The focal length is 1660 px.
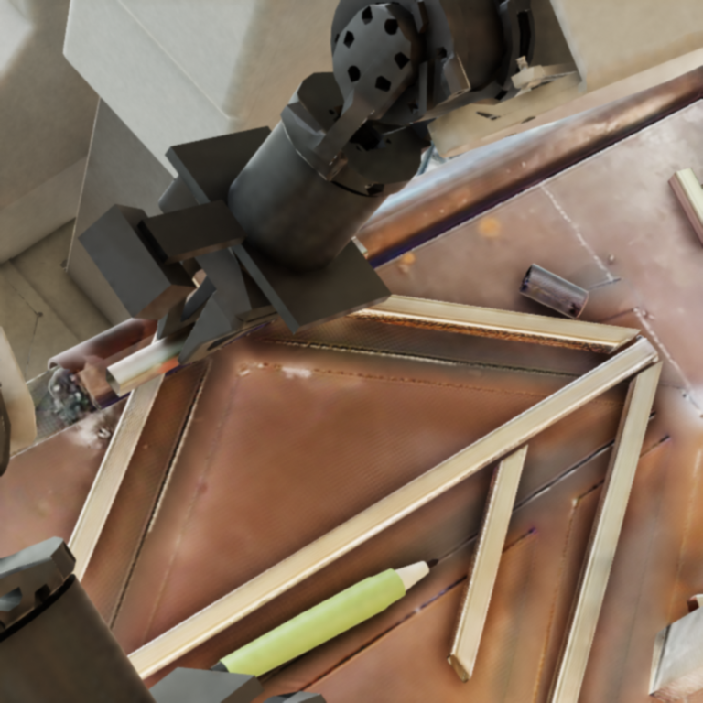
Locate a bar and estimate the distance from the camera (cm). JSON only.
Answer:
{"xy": [166, 355], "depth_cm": 80.4}

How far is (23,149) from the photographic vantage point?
1.281 meters

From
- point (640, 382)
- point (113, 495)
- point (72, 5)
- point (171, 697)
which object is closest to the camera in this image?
point (171, 697)

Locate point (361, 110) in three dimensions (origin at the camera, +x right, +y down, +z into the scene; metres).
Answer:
(0.004, -0.095, 0.657)

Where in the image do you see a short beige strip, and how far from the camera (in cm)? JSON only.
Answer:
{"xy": [488, 532], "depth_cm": 83.5}

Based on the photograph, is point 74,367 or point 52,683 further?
point 74,367

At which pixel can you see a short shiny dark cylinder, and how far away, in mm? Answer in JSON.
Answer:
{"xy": [534, 287], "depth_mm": 899}

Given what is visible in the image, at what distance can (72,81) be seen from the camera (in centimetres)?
128.0

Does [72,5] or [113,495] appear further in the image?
[72,5]

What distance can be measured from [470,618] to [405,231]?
0.732ft

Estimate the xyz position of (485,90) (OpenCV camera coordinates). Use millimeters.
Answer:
(54, -105, 670)

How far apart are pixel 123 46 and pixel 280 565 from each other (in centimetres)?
40.3

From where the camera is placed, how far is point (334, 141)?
0.665m

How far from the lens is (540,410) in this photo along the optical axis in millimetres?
870

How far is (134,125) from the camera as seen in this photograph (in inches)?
43.47

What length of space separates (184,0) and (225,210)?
27.4 cm

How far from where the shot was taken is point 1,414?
0.487 metres

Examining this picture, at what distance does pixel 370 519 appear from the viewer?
82.2 cm

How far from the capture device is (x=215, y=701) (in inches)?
19.97

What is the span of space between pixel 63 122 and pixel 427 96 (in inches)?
27.72

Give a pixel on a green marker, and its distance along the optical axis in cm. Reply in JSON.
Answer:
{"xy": [282, 646], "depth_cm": 78.1}
